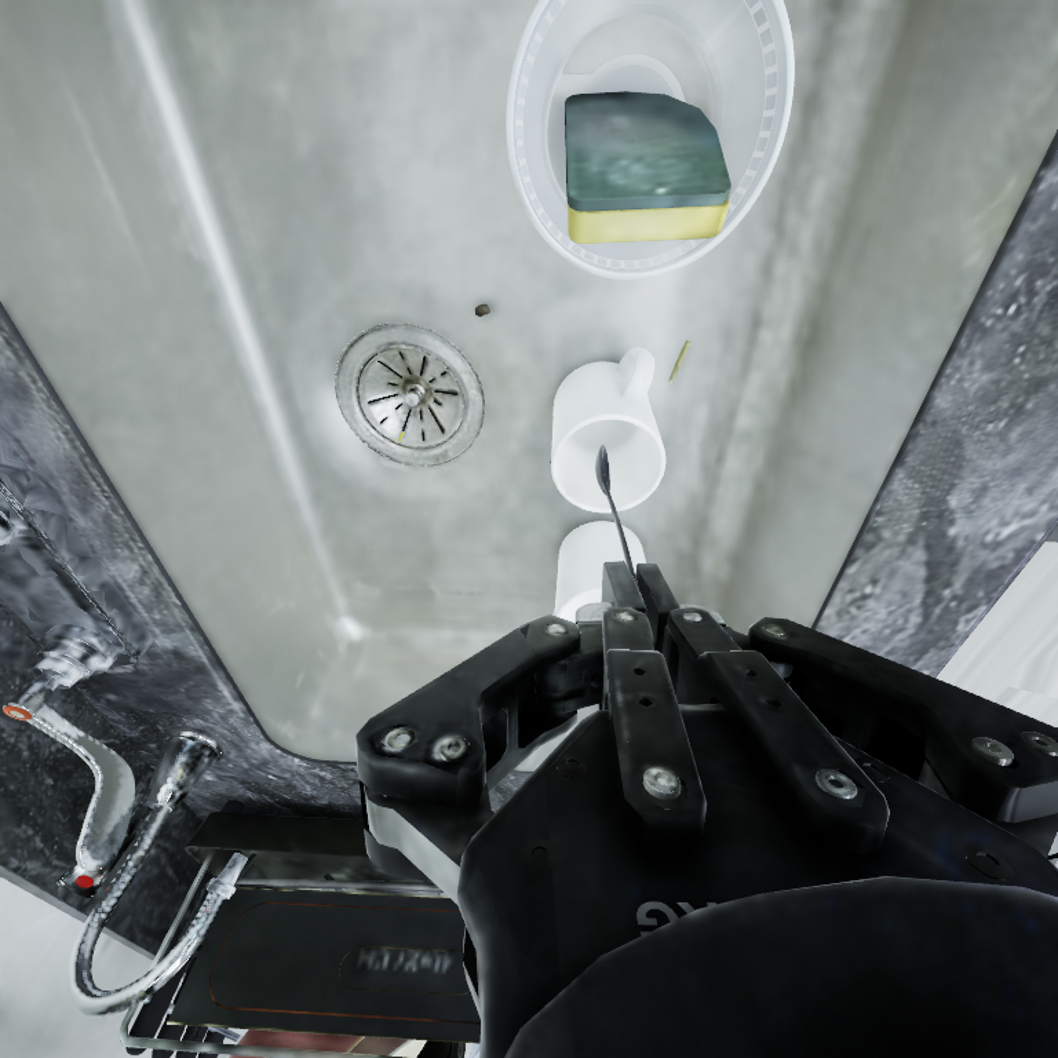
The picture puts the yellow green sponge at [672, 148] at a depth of 9.0in.
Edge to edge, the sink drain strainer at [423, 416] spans 3.2in.
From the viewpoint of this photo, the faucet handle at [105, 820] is 11.9in away.
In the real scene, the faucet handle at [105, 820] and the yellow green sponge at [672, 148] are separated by 19.2in, point to point.
